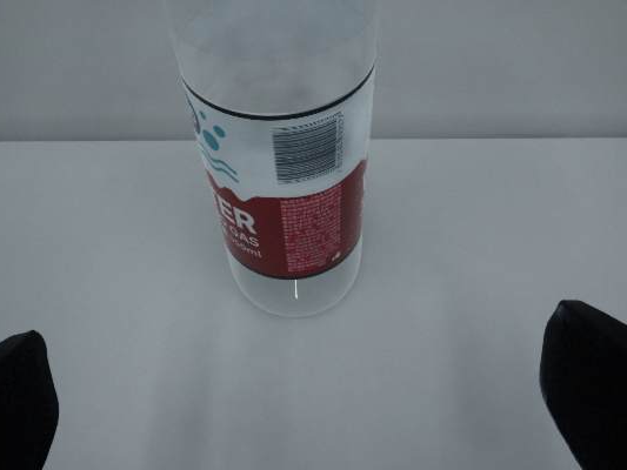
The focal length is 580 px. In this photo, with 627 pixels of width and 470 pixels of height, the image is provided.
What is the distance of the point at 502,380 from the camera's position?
0.251 metres

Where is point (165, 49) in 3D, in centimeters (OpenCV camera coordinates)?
(-8.0, -10.1, 31.6)

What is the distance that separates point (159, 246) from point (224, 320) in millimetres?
56

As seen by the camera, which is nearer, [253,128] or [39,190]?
[253,128]

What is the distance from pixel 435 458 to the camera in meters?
0.233

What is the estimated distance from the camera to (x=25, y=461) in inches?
4.15

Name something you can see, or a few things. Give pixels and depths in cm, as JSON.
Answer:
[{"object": "clear water bottle", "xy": [307, 56], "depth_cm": 14.9}]

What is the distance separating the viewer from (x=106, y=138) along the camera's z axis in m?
0.371

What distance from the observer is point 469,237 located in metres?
0.295

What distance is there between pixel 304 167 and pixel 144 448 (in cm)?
13.9

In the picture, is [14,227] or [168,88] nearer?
[14,227]

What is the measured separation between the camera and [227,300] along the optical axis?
27.7 cm

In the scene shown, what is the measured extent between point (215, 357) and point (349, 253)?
3.06 inches

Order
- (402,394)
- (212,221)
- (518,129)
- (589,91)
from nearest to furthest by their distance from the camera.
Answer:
(402,394) < (212,221) < (589,91) < (518,129)

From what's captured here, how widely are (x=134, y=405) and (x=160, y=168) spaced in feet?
0.447

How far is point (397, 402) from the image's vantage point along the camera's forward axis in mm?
246

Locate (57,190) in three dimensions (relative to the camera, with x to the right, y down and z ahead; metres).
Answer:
(-0.141, -0.024, 0.319)

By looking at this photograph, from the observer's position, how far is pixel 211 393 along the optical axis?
251mm
